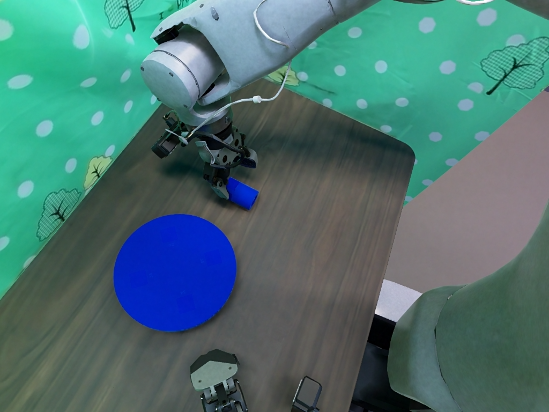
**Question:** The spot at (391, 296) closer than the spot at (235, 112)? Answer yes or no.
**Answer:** no

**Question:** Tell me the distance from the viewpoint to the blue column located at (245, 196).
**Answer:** It's roughly 25.8 inches from the lens.

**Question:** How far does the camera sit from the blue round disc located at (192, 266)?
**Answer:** About 22.6 inches from the camera.

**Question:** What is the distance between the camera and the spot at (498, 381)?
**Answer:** Estimated at 13.6 inches.

